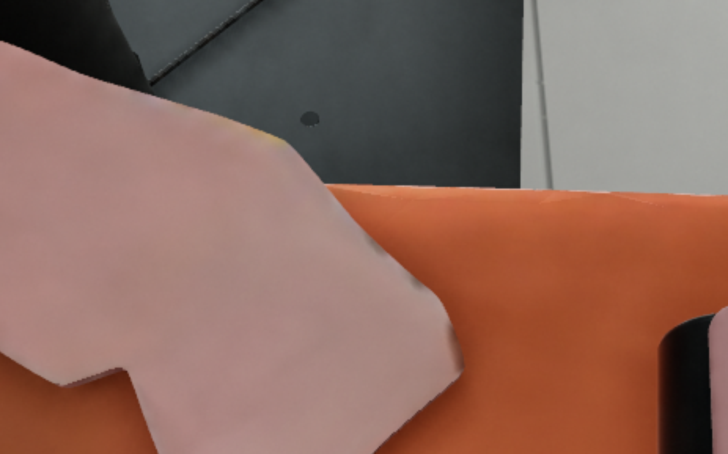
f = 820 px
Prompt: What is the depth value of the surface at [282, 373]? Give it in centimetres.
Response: 11.4

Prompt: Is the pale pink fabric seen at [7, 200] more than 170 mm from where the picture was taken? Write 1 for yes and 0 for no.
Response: 0

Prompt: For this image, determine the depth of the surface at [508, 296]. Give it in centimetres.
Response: 12.1

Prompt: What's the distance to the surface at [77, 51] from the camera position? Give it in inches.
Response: 11.1

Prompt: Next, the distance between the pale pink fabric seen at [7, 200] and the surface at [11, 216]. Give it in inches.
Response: 0.1

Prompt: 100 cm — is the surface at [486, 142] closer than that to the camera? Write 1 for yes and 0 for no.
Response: 1

